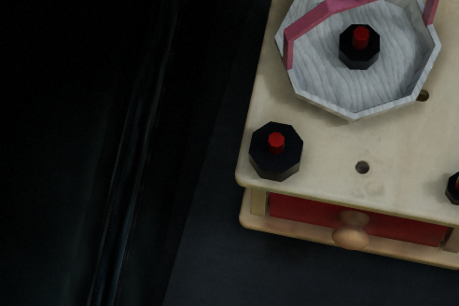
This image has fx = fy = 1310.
Estimate the weight located at 351,42's real width, not how big it looks in the image.

2.4 centimetres

How much jaw opening does the large weight located at 274,141 require?
A. 6.2 centimetres
B. 3.1 centimetres

B.

In three-dimensional space, how far apart are the weight located at 351,42 and the octagonal container located at 315,74?
A. 1.7 centimetres
B. 2.9 centimetres
C. 0.9 centimetres
D. 5.2 centimetres

B.

